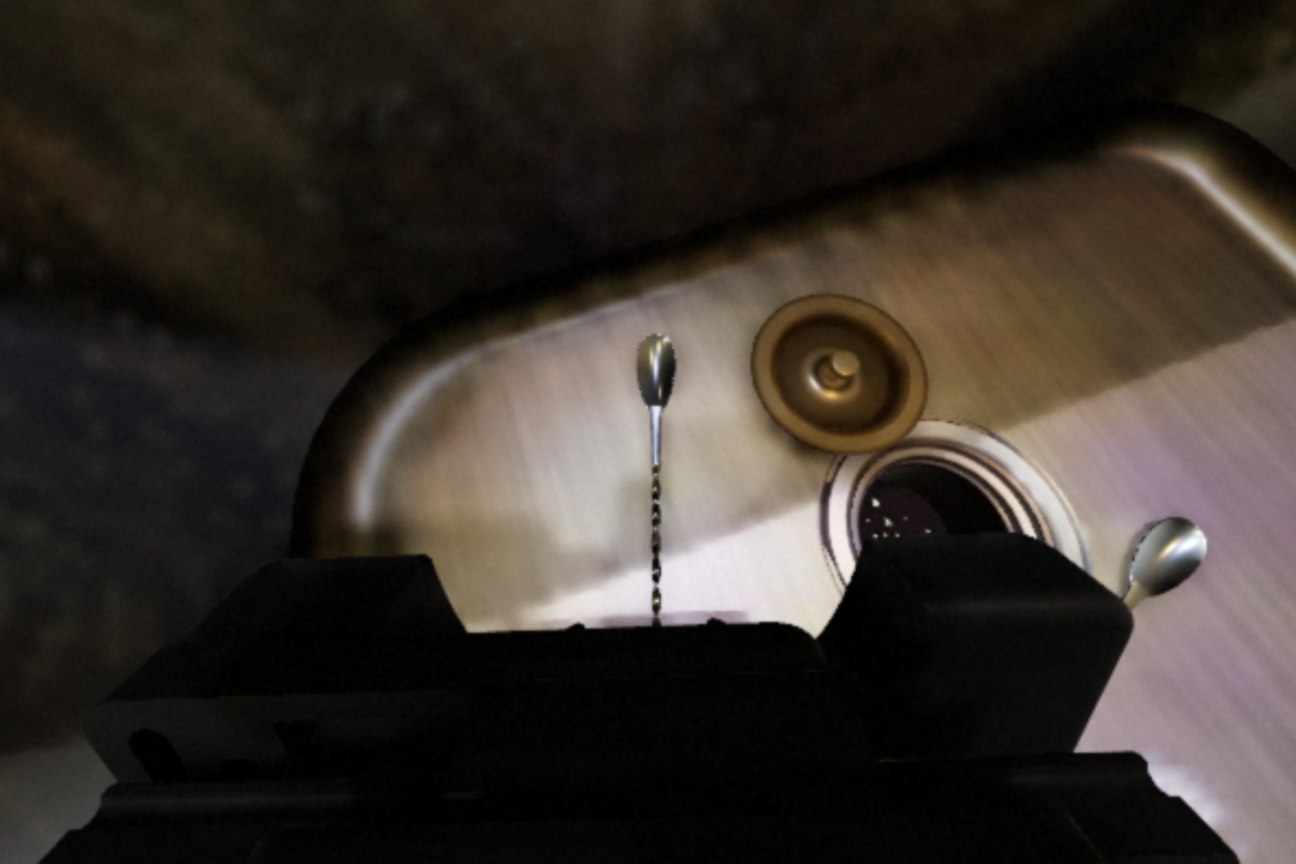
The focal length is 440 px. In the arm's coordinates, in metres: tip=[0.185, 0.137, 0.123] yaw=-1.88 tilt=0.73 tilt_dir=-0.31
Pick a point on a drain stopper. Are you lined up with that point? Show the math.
Drain stopper: at (832, 365)
Where the gripper would land, going straight down: (644, 617)
Offset right in the picture ≈ 0.090 m
Offset up in the picture ≈ 0.102 m
Picture right, in the arm's axes = (cos(yaw), sin(yaw)) = (cos(-1.88), sin(-1.88)) = (-0.304, -0.953)
Picture up, in the arm's axes = (-sin(yaw), cos(yaw)) = (0.953, -0.304)
Move = offset right × picture right + offset up × picture up = 0.090 × (-0.304, -0.953) + 0.102 × (0.953, -0.304) = (0.070, -0.117) m
Target = tip + move = (0.185, 0.137) + (0.070, -0.117) = (0.255, 0.020) m
Distance to move = √(0.070² + (-0.117)²) = 0.136 m
Lined up (within 0.02 m)? 0.136 ≥ 0.02, so no
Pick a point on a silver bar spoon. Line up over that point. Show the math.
Silver bar spoon: at (657, 369)
Where the gripper would land, going straight down: (644, 617)
Offset right in the picture ≈ 0.012 m
Offset up in the picture ≈ 0.111 m
Picture right, in the arm's axes = (cos(yaw), sin(yaw)) = (cos(-1.88), sin(-1.88)) = (-0.304, -0.953)
Picture up, in the arm's axes = (-sin(yaw), cos(yaw)) = (0.953, -0.304)
Move = offset right × picture right + offset up × picture up = 0.012 × (-0.304, -0.953) + 0.111 × (0.953, -0.304) = (0.102, -0.045) m
Target = tip + move = (0.185, 0.137) + (0.102, -0.045) = (0.287, 0.092) m
Distance to move = √(0.102² + (-0.045)²) = 0.111 m
Lined up already (within 0.02 m)? 0.111 ≥ 0.02, so no
